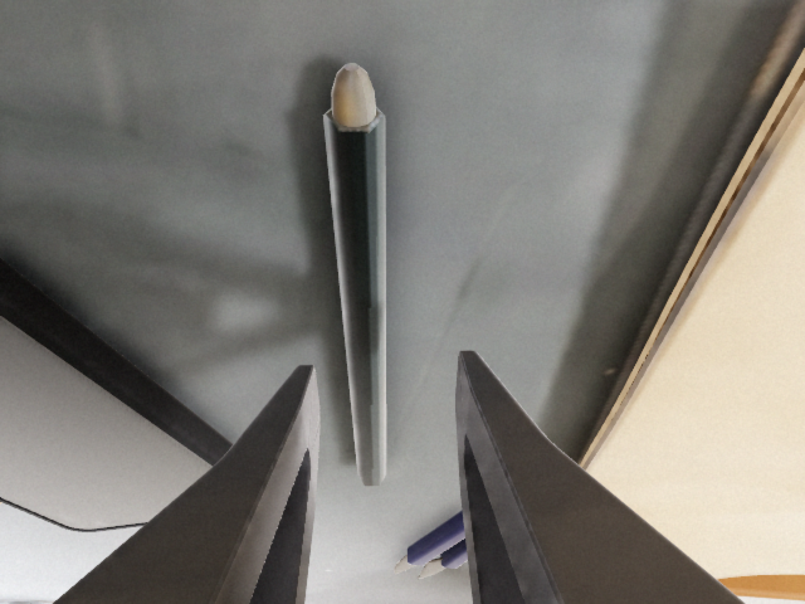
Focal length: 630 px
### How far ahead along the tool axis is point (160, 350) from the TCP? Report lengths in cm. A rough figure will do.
3cm

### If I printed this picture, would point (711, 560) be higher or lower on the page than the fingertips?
lower

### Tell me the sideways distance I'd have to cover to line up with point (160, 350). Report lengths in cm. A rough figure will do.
left: 5cm

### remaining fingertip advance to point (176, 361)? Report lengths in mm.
29mm

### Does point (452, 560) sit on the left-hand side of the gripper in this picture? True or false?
false

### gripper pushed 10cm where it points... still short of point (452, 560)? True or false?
false

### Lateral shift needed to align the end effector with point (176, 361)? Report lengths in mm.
left: 51mm

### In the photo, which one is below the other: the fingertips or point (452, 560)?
point (452, 560)

